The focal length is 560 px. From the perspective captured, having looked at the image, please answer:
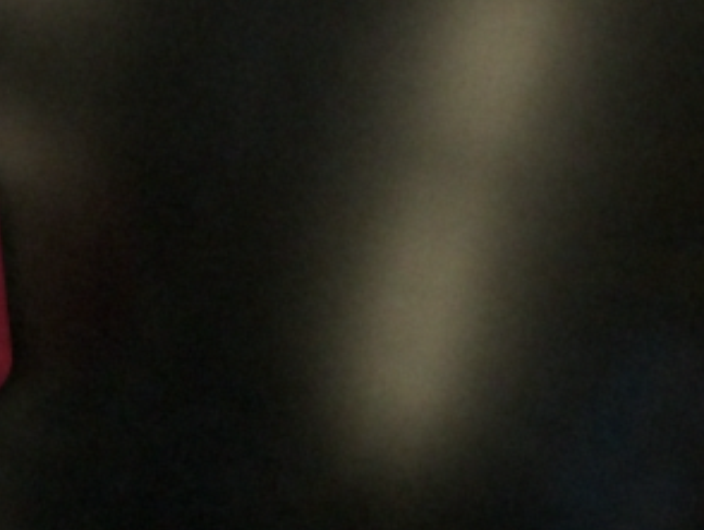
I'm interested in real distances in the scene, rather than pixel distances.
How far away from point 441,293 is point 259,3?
0.063m

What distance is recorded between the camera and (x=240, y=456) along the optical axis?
121mm

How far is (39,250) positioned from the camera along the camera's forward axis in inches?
4.74

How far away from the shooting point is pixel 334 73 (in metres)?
0.109

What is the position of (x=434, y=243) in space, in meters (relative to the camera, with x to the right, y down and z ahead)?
(0.018, -0.004, 0.111)

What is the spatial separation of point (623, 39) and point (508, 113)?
0.026 metres

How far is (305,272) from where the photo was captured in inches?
4.51

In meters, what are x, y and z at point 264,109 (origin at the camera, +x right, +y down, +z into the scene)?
(-0.014, -0.029, 0.111)

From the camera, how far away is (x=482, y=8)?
0.104 metres

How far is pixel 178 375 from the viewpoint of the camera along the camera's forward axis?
4.75 inches

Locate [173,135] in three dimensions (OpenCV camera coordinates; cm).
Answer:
(-3.1, -2.4, 11.4)

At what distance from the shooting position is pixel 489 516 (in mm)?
117

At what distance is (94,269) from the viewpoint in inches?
4.71

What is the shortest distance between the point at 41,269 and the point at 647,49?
123 millimetres

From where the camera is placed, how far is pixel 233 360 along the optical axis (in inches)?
4.68
